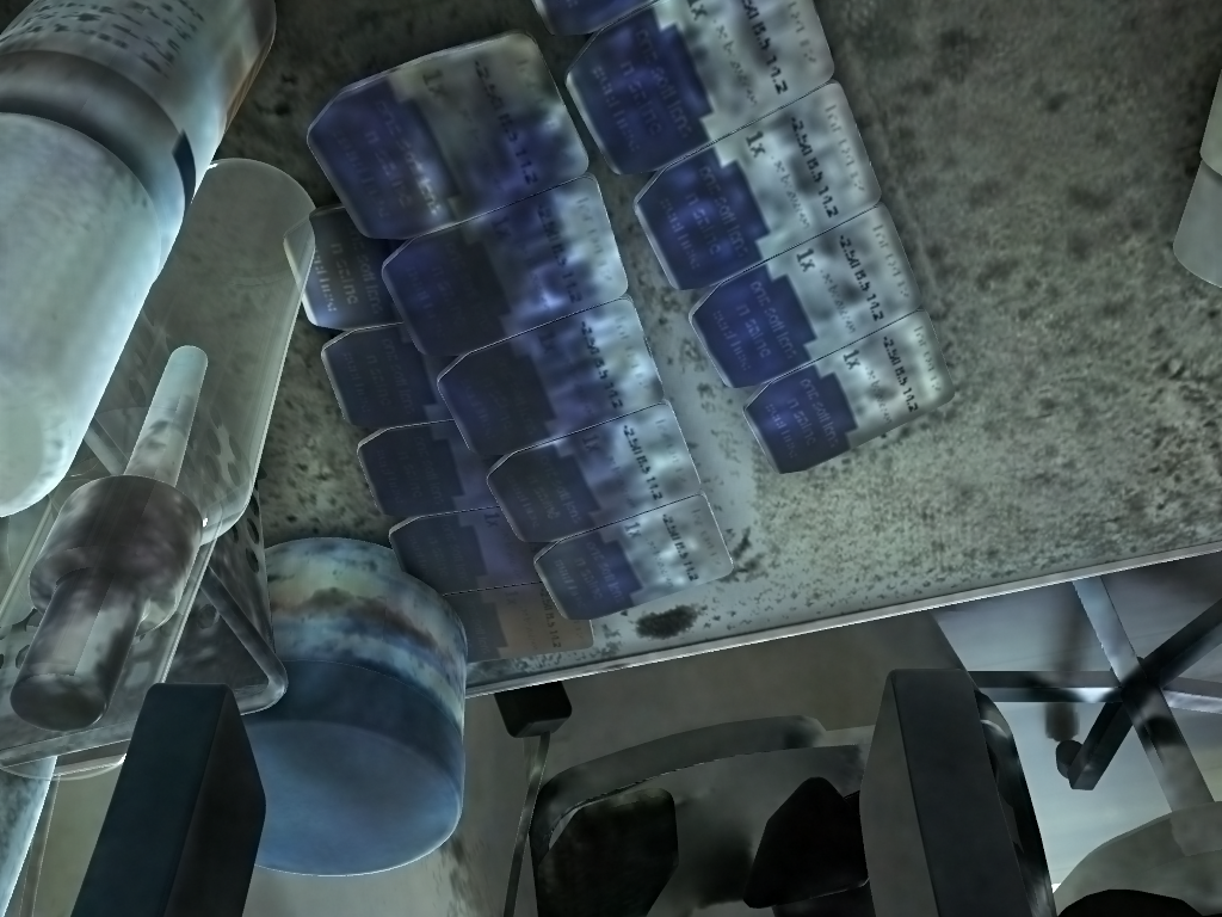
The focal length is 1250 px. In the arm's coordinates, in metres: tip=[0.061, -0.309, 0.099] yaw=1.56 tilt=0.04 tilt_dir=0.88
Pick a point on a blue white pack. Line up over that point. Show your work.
Blue white pack: at (735, 145)
Where the gripper would land: (563, 48)
Offset right in the image ~ 0.032 m
Offset up in the image ~ -0.012 m
Image right, in the arm's axes = (cos(yaw), sin(yaw)) = (cos(1.56), sin(1.56)) = (0.011, 1.000)
Image up, in the arm's axes = (-sin(yaw), cos(yaw)) = (-1.000, 0.011)
Move = offset right * image right + offset up * image up = 0.032 * (0.011, 1.000) + (-0.012) * (-1.000, 0.011) = (0.012, 0.032) m
Goal = tip + move = (0.061, -0.309) + (0.012, 0.032) = (0.073, -0.277) m
Distance to move = sqrt(0.012**2 + 0.032**2) = 0.034 m
Already lined up (within 0.02 m)? 0.034 >= 0.02, so no
